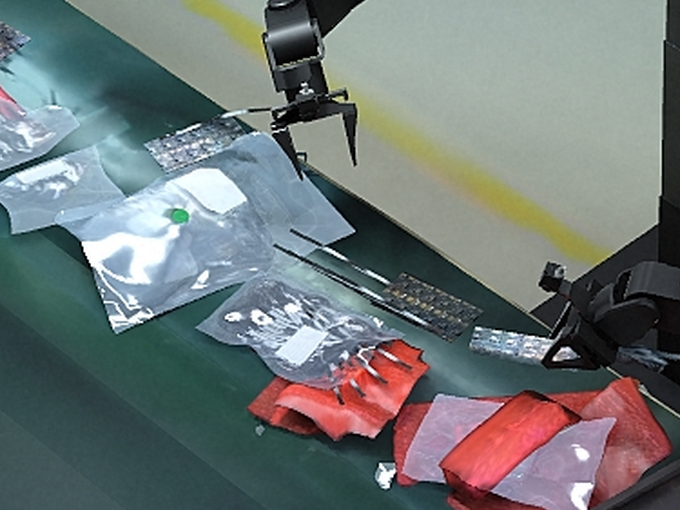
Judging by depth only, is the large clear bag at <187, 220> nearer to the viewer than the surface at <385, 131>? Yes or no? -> Yes.
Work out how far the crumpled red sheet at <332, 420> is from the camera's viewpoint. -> Roughly 4.31 m.
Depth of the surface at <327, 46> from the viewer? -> Roughly 6.13 m.
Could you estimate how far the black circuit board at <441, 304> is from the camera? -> Roughly 4.50 m.
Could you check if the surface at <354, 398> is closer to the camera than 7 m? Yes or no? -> Yes.
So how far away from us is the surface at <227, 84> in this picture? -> Roughly 6.06 m.
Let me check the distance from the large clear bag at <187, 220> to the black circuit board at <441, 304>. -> Roughly 0.37 m.
